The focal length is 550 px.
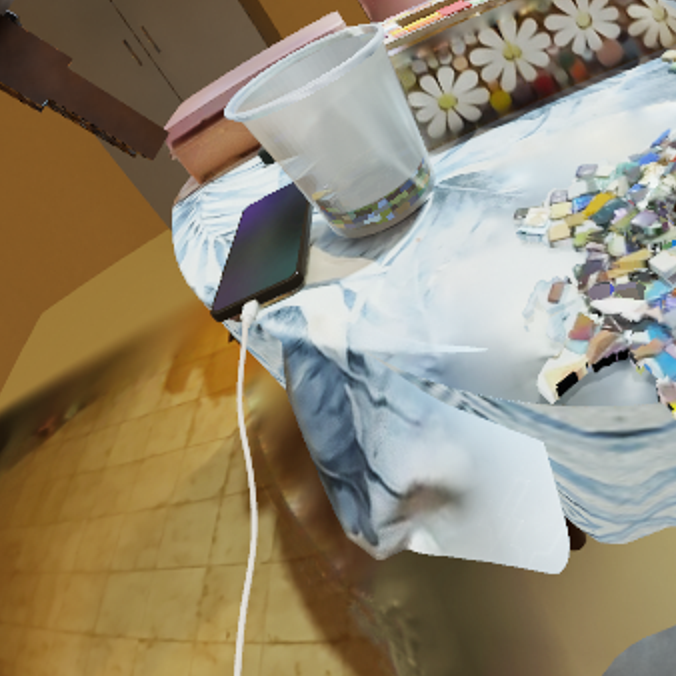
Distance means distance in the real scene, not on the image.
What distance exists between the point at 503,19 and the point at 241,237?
0.276 meters

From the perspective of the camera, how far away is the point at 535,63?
36.6 centimetres

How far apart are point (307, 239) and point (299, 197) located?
69 mm

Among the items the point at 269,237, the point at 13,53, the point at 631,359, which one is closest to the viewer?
the point at 13,53

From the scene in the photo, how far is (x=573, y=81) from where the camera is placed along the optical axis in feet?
1.223

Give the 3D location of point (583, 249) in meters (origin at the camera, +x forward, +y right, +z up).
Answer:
(0.253, 0.123, 0.045)

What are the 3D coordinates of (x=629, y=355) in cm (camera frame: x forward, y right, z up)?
(20.1, 11.8, -0.7)

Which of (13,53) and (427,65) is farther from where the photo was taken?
(427,65)

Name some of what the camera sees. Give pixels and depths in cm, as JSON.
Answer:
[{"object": "translucent plastic tub", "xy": [339, 119], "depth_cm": 30.3}]

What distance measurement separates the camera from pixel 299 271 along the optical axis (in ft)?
1.204

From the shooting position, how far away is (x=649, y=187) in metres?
0.246

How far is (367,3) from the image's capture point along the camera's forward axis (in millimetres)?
523

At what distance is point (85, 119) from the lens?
0.162m

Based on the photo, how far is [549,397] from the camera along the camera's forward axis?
0.207 metres

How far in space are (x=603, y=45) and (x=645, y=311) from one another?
0.277 metres

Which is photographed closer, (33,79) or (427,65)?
(33,79)

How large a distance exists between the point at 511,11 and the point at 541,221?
0.190 meters

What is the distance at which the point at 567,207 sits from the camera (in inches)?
10.93
